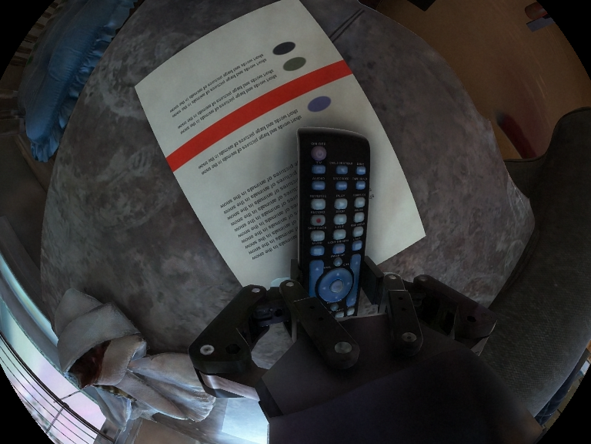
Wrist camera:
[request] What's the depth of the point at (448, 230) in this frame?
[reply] roughly 174 millimeters
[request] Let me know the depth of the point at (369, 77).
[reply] roughly 143 millimeters
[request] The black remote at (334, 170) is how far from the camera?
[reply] roughly 129 millimeters
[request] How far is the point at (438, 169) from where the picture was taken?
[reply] roughly 161 millimeters
